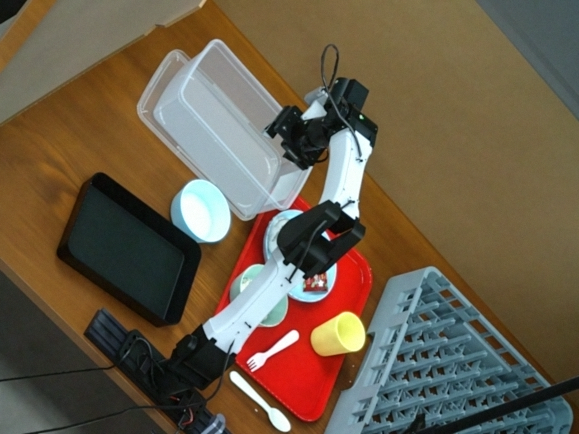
| distance from camera to the surface at (415, 389) | 13 feet |
| viewer distance to the white fork near (293, 335) | 12 feet |
| the black tray near (158, 279) depth (from camera) | 12 feet |
| the yellow cup near (339, 339) distance to camera | 12 feet |
